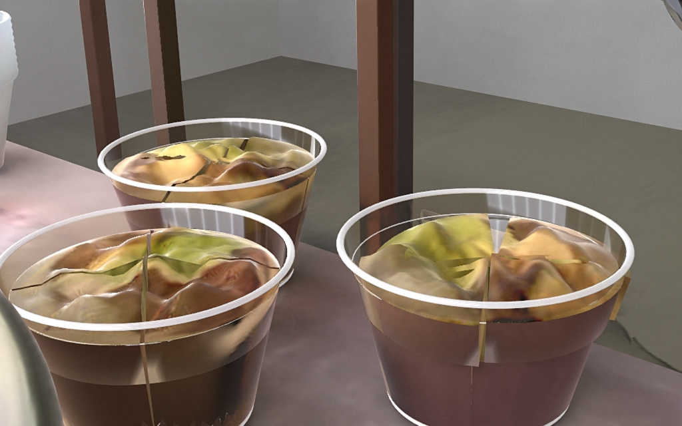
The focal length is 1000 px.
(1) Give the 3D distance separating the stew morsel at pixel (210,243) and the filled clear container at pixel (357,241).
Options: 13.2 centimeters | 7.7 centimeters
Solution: 7.7 centimeters
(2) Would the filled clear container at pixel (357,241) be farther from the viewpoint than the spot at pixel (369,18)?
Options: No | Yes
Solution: No
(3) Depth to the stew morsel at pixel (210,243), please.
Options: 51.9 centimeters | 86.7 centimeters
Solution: 51.9 centimeters
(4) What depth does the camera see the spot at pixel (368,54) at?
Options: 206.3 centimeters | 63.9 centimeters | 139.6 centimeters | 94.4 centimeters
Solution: 206.3 centimeters
